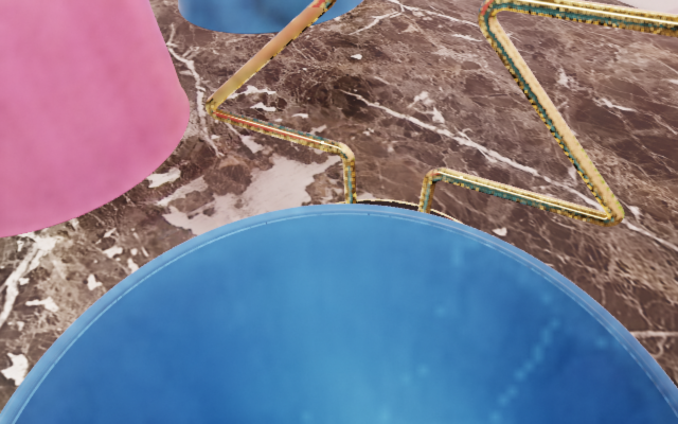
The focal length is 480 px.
Question: Where along the depth axis is point (144, 346), counting from the camera?
(a) 0.040 metres
(b) 0.076 metres
Answer: b

Question: Less than 0.06 metres between the lens and the gold wine glass rack at (608, 12)?
(a) Yes
(b) No
Answer: b

Question: What's the depth to point (263, 161)?
(a) 0.349 metres
(b) 0.575 metres
Answer: a

